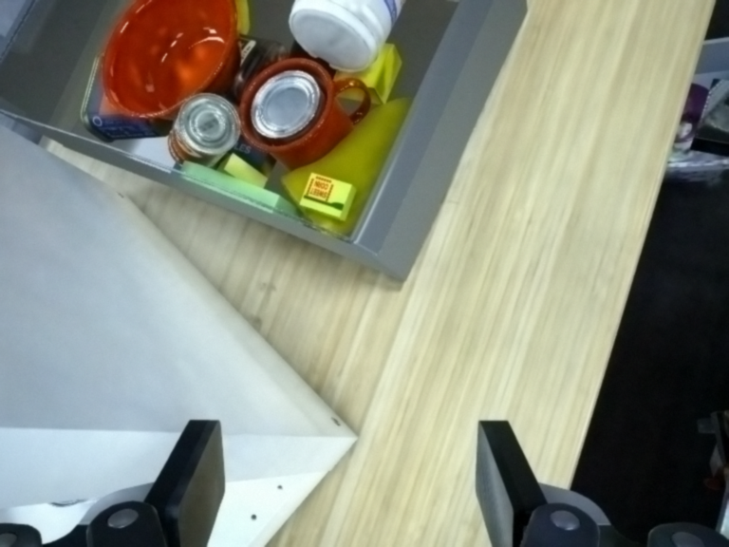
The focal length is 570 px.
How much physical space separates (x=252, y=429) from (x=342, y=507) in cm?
18.0

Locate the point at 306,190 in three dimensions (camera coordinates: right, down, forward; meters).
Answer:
(-0.050, -0.072, 0.492)

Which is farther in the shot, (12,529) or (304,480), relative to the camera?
(304,480)

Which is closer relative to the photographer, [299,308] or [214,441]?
[214,441]

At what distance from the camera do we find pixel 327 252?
536 mm

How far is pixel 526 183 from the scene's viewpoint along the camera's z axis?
490 mm

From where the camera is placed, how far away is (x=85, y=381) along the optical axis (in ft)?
0.782

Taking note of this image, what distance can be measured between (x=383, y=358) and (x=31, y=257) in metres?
0.280

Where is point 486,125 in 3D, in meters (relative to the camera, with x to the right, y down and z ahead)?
(0.111, -0.134, 0.517)

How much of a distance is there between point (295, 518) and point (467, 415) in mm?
169

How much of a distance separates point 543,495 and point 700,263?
1.471m

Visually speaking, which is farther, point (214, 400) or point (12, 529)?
point (214, 400)

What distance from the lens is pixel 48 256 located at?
32.5 cm

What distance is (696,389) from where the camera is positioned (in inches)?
51.05

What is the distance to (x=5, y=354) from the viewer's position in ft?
0.698

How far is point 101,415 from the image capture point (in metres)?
0.225

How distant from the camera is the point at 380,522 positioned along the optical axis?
45.3cm
